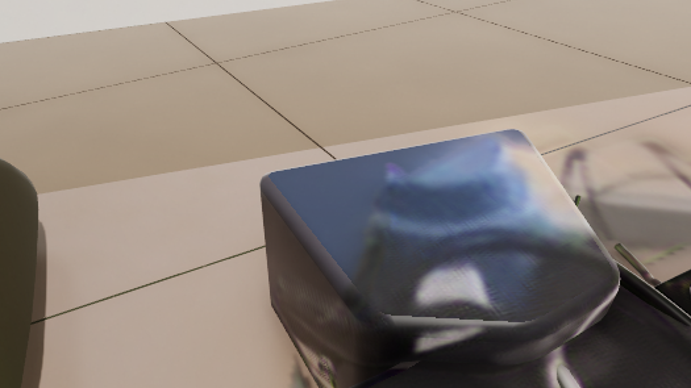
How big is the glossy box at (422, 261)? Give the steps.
True size ≈ 15.6 cm
Opposite edges: (269, 289), (594, 231)
Apparent size = √((594 - 269)² + (289 - 231)²) = 330 px
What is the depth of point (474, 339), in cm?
17.8
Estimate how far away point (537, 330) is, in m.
0.176
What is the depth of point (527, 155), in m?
0.260
